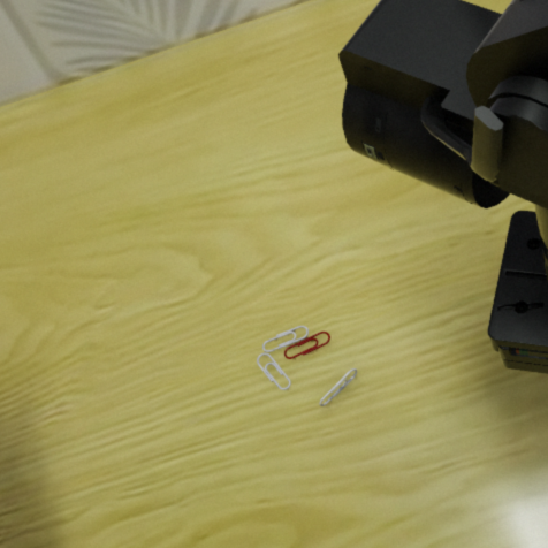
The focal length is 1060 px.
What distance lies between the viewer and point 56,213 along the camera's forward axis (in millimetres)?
712

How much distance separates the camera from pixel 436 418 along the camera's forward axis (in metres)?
0.564

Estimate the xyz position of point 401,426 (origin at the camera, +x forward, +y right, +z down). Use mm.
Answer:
(568, 69, 82)

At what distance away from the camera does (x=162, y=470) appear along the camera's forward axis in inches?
23.54

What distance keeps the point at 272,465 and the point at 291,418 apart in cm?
2.8

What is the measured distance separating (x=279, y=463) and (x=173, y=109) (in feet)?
0.887

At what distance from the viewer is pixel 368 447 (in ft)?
1.863

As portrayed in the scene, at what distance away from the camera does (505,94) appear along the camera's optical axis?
0.284 metres

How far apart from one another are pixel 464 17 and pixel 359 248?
0.280 meters

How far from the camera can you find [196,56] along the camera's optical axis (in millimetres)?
745

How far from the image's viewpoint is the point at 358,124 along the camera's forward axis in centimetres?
39.3

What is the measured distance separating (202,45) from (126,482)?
316 mm

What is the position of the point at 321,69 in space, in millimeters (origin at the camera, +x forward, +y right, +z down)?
(707, 32, -136)

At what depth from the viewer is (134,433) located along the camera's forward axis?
615 millimetres

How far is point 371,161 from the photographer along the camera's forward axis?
659mm

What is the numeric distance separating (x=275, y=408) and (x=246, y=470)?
1.50 inches

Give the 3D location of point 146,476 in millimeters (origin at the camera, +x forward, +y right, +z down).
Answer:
(599, -70, 113)
